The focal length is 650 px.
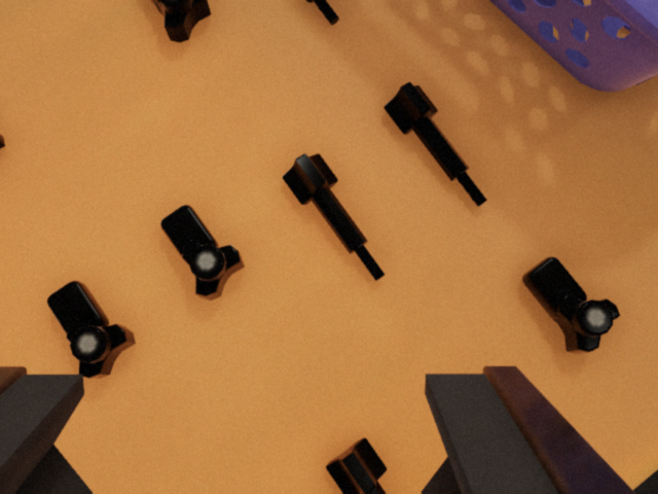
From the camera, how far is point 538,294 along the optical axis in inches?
8.10

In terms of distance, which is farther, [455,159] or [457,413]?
[455,159]

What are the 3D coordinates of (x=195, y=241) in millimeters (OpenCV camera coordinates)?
(-42, -2, 205)

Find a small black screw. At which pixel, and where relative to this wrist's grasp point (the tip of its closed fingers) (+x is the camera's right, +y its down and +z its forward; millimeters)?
(301,181), offset (1, -46, 125)

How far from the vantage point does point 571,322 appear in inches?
7.85

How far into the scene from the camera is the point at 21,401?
0.074 m

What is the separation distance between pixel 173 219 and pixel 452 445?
0.513 ft

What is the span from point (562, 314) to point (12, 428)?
168mm

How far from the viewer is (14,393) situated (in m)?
0.076

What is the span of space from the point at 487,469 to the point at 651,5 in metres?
0.145

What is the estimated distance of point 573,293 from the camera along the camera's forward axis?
0.203m

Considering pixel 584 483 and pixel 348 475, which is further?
pixel 348 475

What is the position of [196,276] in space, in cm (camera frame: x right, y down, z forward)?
(-4.0, 0.9, 19.6)

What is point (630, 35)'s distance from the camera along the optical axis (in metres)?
0.185

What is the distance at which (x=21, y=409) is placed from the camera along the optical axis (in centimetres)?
7.2

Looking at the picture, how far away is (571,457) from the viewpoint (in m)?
0.062

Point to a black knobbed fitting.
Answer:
(577, 330)

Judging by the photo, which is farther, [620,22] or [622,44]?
[620,22]

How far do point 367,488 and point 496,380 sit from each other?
4.72 inches
